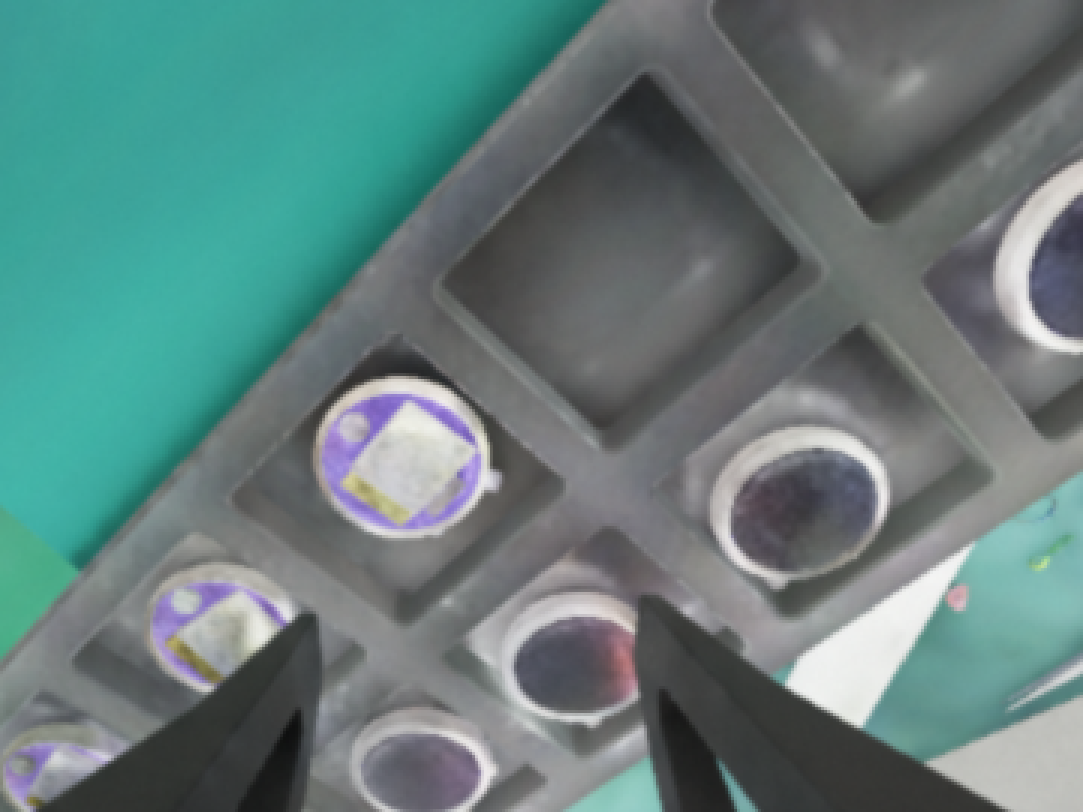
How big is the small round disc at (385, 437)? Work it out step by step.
Physical size ≈ 4.6 cm
Endpoints: (349, 391), (454, 523)
Size in pixels = sqrt((454 - 349)^2 + (523 - 391)^2) = 169 px
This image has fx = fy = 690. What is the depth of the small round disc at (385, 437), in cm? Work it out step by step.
Depth = focal length * physical size / size in pixels = 690 * 4.6 / 169 = 18.8 cm
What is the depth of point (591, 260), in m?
0.163
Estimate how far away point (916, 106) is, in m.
0.149
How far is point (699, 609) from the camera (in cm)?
20.4
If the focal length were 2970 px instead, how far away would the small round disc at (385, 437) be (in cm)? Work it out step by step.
Depth = focal length * physical size / size in pixels = 2970 * 4.6 / 169 = 80.8 cm
